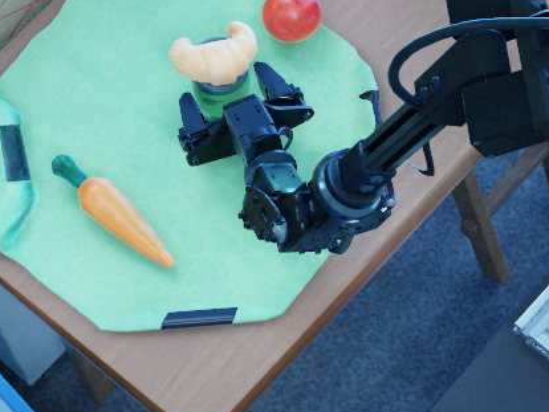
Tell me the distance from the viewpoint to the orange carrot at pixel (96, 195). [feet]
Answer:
4.2 feet
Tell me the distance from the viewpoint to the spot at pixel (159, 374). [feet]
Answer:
4.1 feet
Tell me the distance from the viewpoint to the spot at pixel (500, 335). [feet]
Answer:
4.2 feet
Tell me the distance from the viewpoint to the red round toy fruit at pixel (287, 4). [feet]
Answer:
4.3 feet
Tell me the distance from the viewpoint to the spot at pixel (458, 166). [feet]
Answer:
4.3 feet
